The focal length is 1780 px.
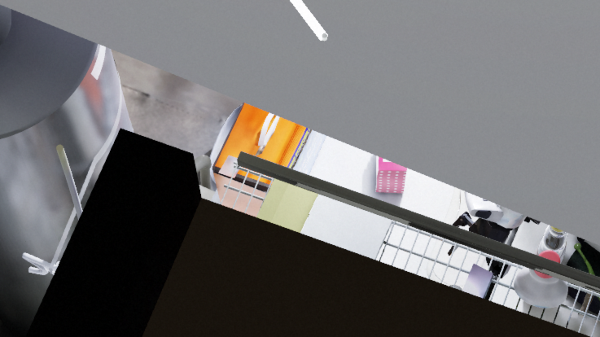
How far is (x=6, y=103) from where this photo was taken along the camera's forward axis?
3.280 metres

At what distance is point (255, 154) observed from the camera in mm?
3974

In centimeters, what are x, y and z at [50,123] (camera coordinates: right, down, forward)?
(-46.5, -8.4, 331.5)

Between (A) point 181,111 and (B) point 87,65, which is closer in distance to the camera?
(B) point 87,65

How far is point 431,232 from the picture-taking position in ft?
8.249

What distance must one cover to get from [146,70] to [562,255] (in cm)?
172.9

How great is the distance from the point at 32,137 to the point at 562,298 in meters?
1.043

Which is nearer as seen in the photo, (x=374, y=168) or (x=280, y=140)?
(x=280, y=140)

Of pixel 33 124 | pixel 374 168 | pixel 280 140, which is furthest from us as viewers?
pixel 374 168

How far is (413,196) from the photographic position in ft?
13.896

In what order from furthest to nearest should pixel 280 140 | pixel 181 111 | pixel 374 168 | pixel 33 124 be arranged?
1. pixel 181 111
2. pixel 374 168
3. pixel 280 140
4. pixel 33 124

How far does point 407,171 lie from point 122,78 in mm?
1395

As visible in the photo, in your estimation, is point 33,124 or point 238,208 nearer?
point 33,124

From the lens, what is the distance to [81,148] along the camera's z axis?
350.6 cm

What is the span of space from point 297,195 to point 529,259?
3.441 feet

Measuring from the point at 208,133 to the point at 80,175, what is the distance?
1716 mm

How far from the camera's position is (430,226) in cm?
250.3

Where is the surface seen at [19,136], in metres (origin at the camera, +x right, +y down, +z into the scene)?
(-0.517, -0.059, 3.284)

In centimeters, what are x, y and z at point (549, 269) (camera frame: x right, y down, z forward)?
(34.7, 14.1, 247.7)

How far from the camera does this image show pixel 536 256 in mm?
2485

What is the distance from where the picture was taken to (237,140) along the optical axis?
13.121 ft

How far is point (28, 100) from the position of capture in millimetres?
3283

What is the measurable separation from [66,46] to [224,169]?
742 millimetres
